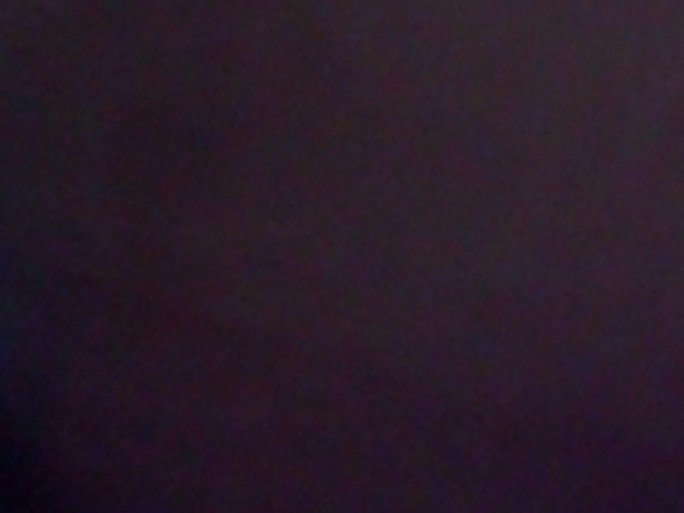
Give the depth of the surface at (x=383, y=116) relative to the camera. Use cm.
4.8 cm

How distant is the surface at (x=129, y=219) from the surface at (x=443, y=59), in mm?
14 mm

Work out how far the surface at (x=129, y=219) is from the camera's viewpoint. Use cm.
5.3 cm

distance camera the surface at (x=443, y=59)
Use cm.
4.6 cm

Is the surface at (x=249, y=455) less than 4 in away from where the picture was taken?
yes

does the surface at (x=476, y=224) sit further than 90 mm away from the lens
no

